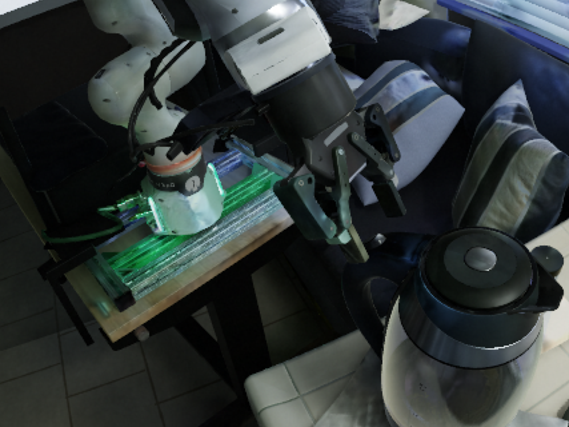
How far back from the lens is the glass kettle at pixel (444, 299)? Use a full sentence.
Judging by eye, the glass kettle at pixel (444, 299) is 417 millimetres from the camera.
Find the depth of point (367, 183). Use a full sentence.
The depth of point (367, 183) is 1568 millimetres.
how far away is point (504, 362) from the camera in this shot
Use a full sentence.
The picture puts point (504, 362) at a depth of 402 millimetres.
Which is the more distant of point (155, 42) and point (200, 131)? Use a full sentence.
Comparing point (155, 42) with point (200, 131), the object at greater depth is point (155, 42).
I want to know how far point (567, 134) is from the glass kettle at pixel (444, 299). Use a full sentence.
The vector from point (567, 134) to the glass kettle at pixel (444, 299) has a length of 1116 millimetres.
